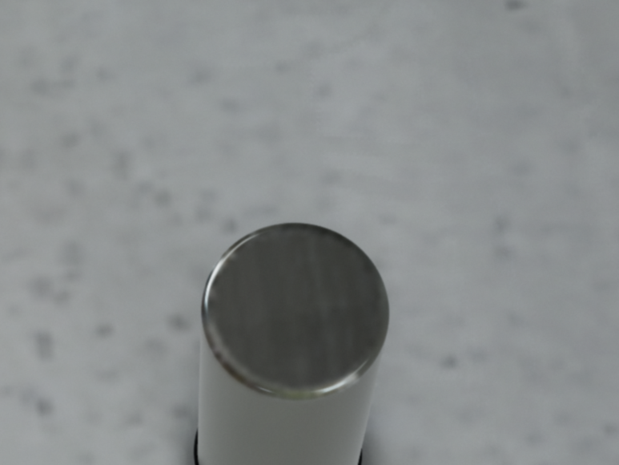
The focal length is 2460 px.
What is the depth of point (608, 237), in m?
0.503
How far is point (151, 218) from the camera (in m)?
0.502
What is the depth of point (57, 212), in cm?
50.2
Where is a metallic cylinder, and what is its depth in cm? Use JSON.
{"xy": [306, 376], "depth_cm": 40.2}
